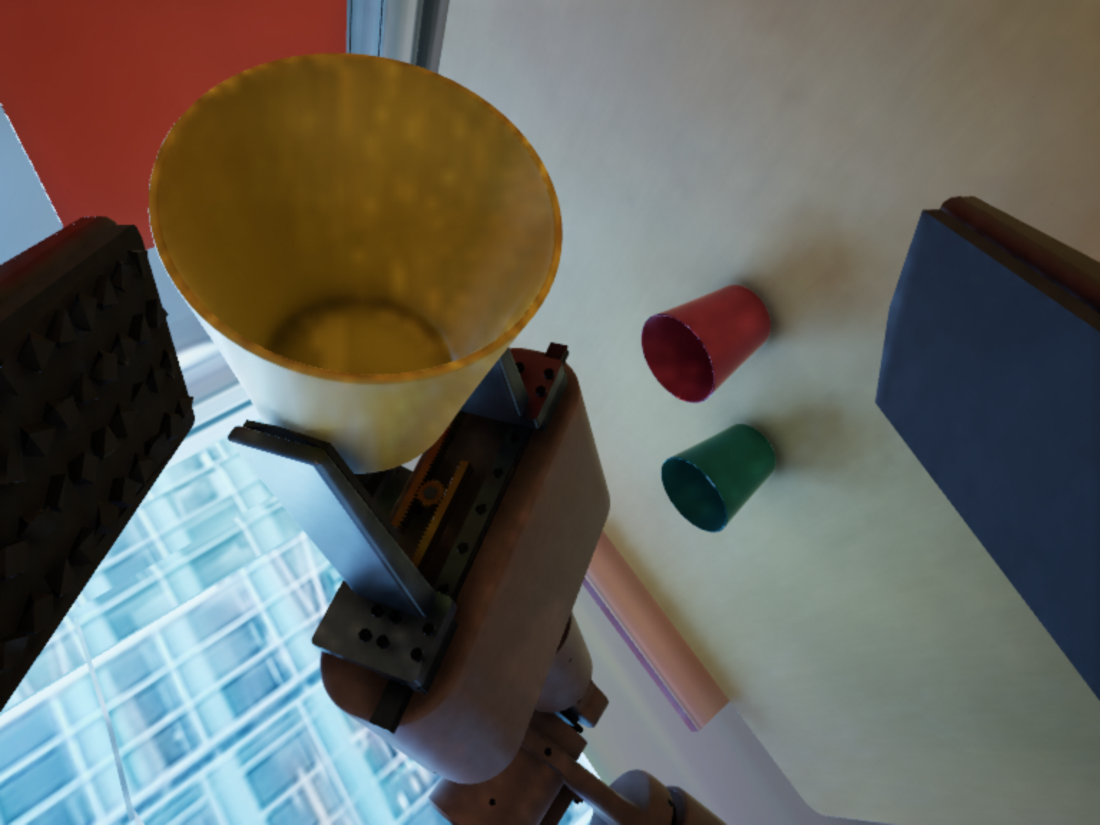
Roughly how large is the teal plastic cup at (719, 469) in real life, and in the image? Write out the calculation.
Physical span ≈ 10.1 cm
Edge pixels: (678, 511), (758, 431)
Span in pixels = √((758 − 678)² + (511 − 431)²) = 113 px
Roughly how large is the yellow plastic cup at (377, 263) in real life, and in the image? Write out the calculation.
Physical span ≈ 7.6 cm
Edge pixels: (183, 113), (499, 357)
Span in pixels = √((499 − 183)² + (357 − 113)²) = 399 px
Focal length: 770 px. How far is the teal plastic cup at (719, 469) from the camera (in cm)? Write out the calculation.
Depth = focal length × physical span ÷ span in pixels = 770 × 10.1 ÷ 113 = 68.8 cm
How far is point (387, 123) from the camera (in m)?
0.173
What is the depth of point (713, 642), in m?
0.943
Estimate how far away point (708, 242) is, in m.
0.613
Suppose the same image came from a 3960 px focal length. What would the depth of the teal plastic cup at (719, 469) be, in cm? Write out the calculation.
Depth = focal length × physical span ÷ span in pixels = 3960 × 10.1 ÷ 113 = 353.9 cm
